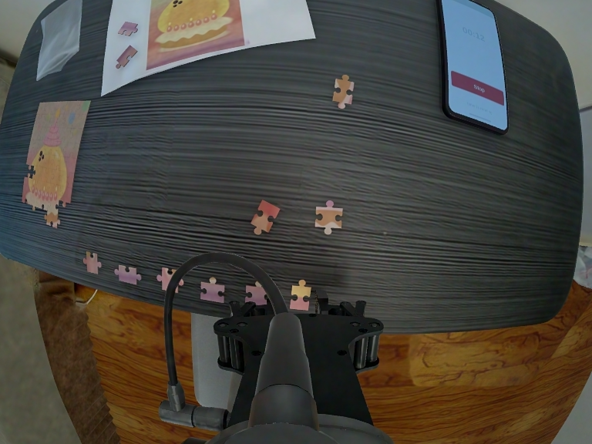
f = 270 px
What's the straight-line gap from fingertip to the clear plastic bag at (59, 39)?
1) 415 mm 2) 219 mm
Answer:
1
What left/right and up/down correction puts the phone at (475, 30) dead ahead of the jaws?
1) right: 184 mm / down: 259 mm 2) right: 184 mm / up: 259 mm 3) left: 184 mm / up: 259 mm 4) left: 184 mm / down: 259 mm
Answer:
2
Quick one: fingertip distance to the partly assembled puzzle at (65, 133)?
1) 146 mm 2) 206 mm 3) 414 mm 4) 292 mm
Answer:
4
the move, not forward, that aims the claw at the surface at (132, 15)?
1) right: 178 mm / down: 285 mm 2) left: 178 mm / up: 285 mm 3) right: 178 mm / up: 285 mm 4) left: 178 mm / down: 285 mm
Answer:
2
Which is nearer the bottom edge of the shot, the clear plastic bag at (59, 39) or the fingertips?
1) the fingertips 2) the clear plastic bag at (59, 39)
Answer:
1
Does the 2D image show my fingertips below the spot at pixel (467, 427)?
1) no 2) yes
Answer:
1
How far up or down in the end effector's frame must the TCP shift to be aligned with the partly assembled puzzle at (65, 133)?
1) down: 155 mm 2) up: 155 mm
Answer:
2
